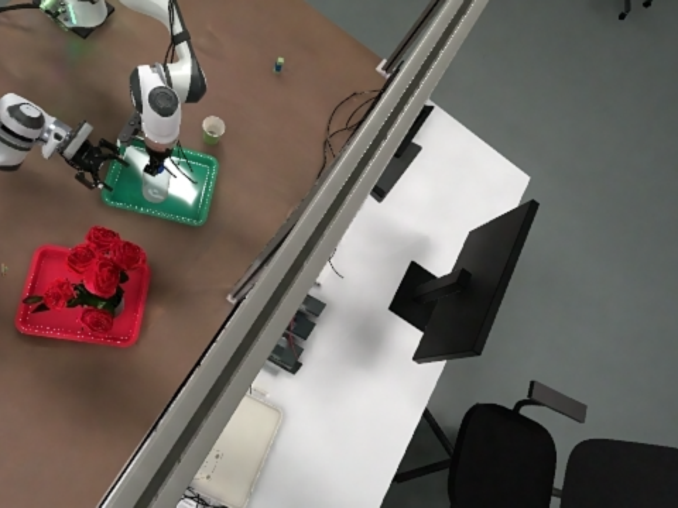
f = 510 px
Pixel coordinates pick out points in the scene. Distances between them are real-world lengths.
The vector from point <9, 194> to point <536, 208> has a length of 1.60 m.
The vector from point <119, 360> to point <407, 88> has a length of 1.27 m.
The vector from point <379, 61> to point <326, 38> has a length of 0.24 m.
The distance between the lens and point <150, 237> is 1.60 m.
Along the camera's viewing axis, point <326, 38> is 2.07 m out.
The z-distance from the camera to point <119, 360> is 1.47 m.
